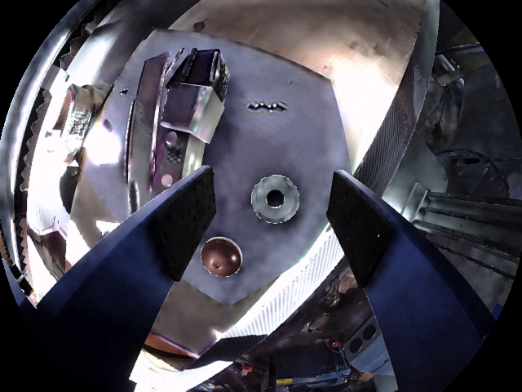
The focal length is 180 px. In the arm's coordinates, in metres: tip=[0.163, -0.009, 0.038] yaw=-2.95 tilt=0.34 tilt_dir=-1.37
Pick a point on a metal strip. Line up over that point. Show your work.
Metal strip: pixel (140, 119)
Where the gripper would land: (272, 191)
Offset right in the picture ≈ -0.094 m
Offset up in the picture ≈ 0.050 m
Picture right, in the arm's axes = (cos(yaw), sin(yaw)) = (cos(-2.95), sin(-2.95)) = (-0.982, -0.190)
Picture up, in the arm's axes = (-sin(yaw), cos(yaw)) = (0.190, -0.982)
Move = offset right × picture right + offset up × picture up = -0.094 × (-0.982, -0.190) + 0.050 × (0.190, -0.982) = (0.102, -0.031) m
Target = tip + move = (0.163, -0.009) + (0.102, -0.031) = (0.265, -0.040) m
Length of the move = √(0.102² + (-0.031)²) = 0.107 m
Lined up already (within 0.02 m)? 0.107 ≥ 0.02, so no
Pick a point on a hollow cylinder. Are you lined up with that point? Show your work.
Hollow cylinder: pixel (65, 149)
Where the gripper would land: (272, 191)
Offset right in the picture ≈ -0.190 m
Offset up in the picture ≈ 0.037 m
Picture right, in the arm's axes = (cos(yaw), sin(yaw)) = (cos(-2.95), sin(-2.95)) = (-0.982, -0.190)
Picture up, in the arm's axes = (-sin(yaw), cos(yaw)) = (0.190, -0.982)
Move = offset right × picture right + offset up × picture up = -0.190 × (-0.982, -0.190) + 0.037 × (0.190, -0.982) = (0.194, 0.000) m
Target = tip + move = (0.163, -0.009) + (0.194, 0.000) = (0.357, -0.009) m
Length of the move = √(0.194² + 0.000²) = 0.194 m
Lined up (within 0.02 m)? 0.194 ≥ 0.02, so no
